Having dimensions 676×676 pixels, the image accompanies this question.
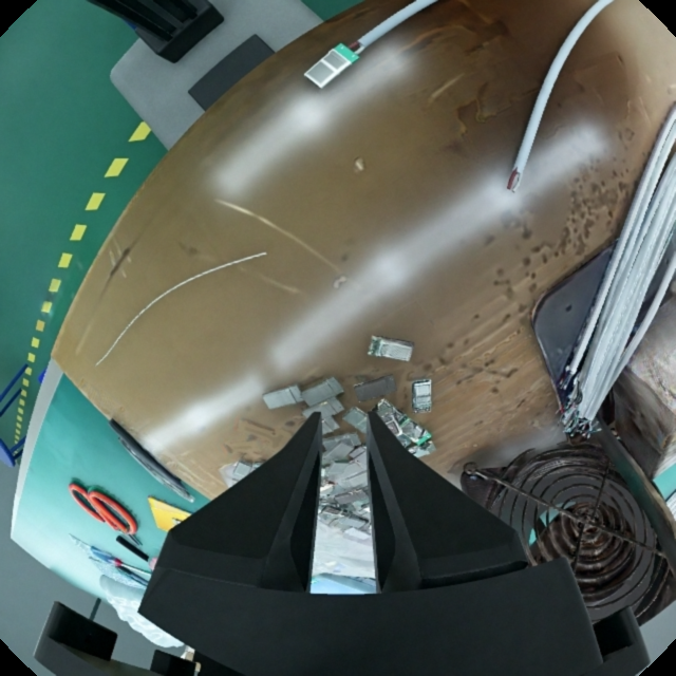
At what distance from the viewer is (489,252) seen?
10.1 cm

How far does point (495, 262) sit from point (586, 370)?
2.88 inches

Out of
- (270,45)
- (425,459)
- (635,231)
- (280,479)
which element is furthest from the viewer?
(270,45)

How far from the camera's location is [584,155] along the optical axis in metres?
0.079

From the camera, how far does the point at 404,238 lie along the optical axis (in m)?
0.101

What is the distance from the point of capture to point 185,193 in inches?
3.74

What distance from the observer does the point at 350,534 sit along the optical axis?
17.7 cm

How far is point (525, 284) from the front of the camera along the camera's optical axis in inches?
4.14

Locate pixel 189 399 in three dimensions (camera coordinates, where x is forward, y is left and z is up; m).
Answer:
(0.137, 0.072, -0.030)

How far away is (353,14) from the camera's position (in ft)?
0.208

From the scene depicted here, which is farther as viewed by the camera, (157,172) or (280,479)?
(157,172)

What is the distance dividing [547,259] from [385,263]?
0.216 feet

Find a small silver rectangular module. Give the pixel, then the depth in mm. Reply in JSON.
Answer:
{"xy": [424, 404], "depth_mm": 128}

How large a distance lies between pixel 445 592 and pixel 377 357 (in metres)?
0.094

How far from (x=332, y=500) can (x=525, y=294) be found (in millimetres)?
149

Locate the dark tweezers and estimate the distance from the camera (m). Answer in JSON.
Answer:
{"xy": [151, 467], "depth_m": 0.164}

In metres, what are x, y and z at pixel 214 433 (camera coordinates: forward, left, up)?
(0.146, 0.063, -0.049)

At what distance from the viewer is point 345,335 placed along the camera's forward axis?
118 mm

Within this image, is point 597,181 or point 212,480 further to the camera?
point 212,480
